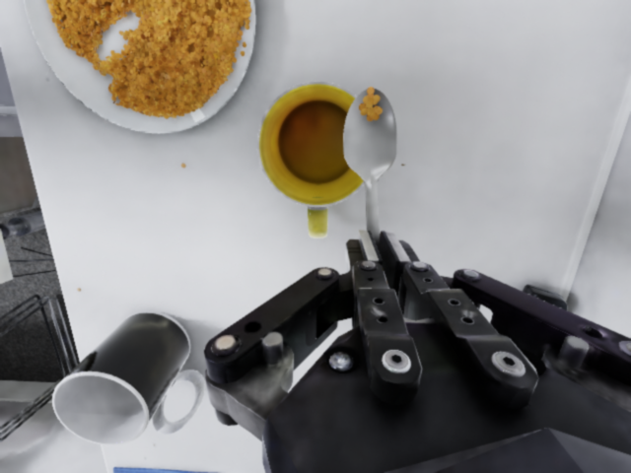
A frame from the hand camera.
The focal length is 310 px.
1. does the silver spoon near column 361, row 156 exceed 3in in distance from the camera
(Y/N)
Y.
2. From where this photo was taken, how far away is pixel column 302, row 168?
About 12.0in.
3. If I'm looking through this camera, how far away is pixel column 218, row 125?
About 11.8in.
